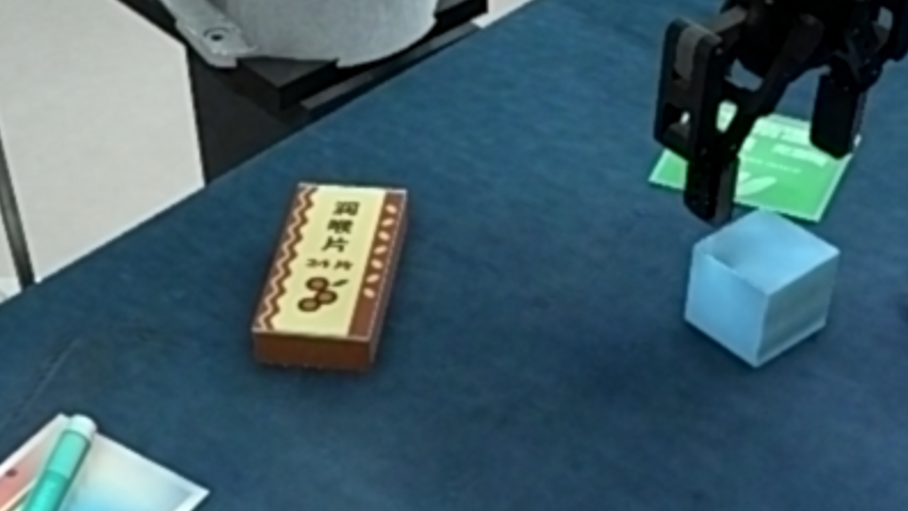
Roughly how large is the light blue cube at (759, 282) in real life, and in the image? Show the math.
Actual span ≈ 6.8 cm
Opposite edges: (722, 346), (795, 224)
Apparent span = √((795 − 722)² + (346 − 224)²) = 142 px
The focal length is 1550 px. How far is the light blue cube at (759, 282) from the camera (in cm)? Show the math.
Distance = focal length × actual span ÷ apparent span = 1550 × 6.8 ÷ 142 = 74.2 cm
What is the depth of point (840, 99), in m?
0.708
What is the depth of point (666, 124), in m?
0.654
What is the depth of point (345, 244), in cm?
79.9
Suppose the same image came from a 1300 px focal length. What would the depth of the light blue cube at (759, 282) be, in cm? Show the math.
Distance = focal length × actual span ÷ apparent span = 1300 × 6.8 ÷ 142 = 62.3 cm
